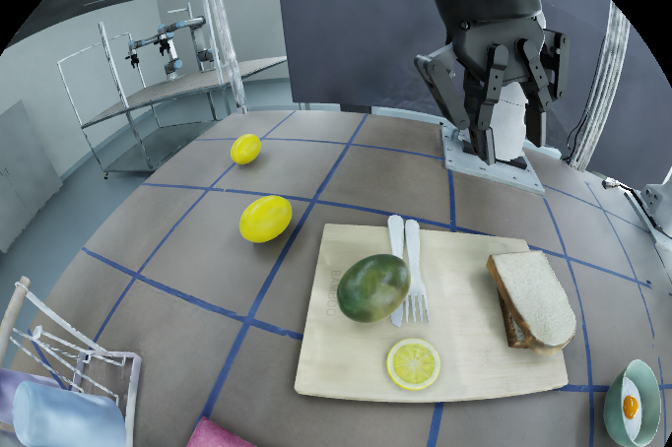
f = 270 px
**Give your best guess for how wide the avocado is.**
My estimate is 8.1 centimeters.

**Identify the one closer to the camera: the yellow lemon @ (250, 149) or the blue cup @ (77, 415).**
The blue cup.

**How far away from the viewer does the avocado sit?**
It's about 24.4 centimeters away.

